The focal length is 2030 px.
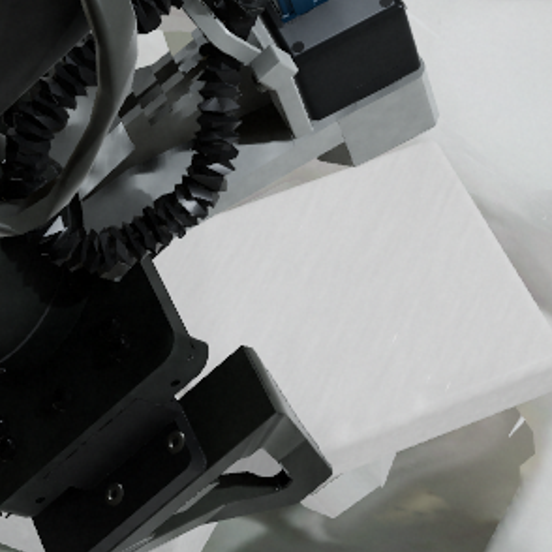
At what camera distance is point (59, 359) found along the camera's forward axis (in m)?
0.47

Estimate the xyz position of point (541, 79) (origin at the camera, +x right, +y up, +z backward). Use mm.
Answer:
(124, 91, -945)

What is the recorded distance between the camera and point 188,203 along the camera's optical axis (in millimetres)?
442

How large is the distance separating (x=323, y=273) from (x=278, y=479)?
0.212ft

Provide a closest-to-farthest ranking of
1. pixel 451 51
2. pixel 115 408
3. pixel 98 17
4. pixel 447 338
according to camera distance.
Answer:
pixel 98 17, pixel 115 408, pixel 447 338, pixel 451 51

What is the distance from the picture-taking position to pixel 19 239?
0.45 meters

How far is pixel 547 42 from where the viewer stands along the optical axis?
3.142 ft

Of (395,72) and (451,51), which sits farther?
(451,51)

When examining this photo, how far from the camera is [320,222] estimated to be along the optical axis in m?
0.57

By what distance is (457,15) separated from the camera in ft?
3.11

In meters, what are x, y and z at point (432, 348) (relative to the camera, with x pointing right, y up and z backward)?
(0.042, -0.019, -0.549)

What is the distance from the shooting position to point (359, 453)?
0.54 metres

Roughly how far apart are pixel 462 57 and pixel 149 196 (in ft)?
1.61

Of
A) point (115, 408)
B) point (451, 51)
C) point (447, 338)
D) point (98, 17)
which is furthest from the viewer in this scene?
point (451, 51)

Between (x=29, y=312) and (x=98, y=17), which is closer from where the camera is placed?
(x=98, y=17)

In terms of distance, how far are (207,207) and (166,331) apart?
30 millimetres

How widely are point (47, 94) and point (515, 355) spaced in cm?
17.4

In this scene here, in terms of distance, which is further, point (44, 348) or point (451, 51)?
point (451, 51)

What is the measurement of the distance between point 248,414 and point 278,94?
0.243ft

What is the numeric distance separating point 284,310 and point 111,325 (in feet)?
0.34

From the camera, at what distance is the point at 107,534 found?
47.4 centimetres

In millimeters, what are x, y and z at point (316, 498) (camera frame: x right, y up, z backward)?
(18, -102, -932)

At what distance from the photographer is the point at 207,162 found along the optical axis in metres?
0.44
